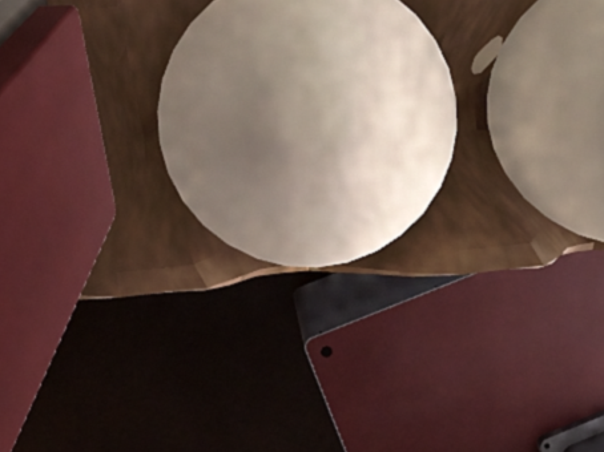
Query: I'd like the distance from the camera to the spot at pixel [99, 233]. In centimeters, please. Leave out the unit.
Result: 7.9
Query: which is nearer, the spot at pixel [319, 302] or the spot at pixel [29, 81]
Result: spot at pixel [29, 81]
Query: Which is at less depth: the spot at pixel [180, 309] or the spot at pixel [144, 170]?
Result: spot at pixel [144, 170]
